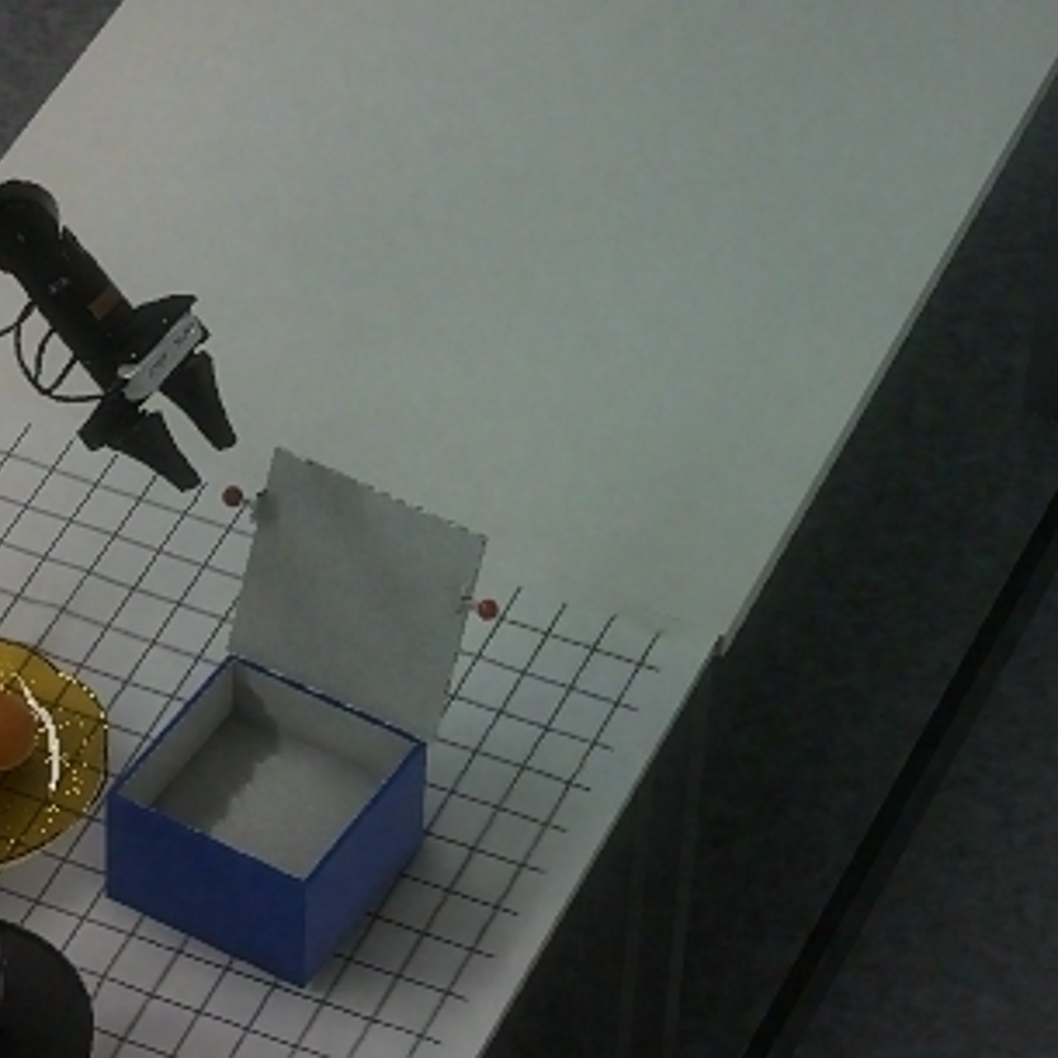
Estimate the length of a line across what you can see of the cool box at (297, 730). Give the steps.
True size ≈ 36.4 cm
Edge pixels: (213, 946), (389, 496)
Apparent size = √((389 − 213)² + (946 − 496)²) = 483 px
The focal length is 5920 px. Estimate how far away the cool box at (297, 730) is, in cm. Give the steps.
Depth = focal length × true size ÷ apparent size = 5920 × 36.4 ÷ 483 = 446.1 cm
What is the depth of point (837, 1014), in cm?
546.0
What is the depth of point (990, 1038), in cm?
545.1
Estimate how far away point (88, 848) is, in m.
4.542
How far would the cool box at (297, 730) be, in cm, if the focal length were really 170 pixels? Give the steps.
Depth = focal length × true size ÷ apparent size = 170 × 36.4 ÷ 483 = 12.8 cm
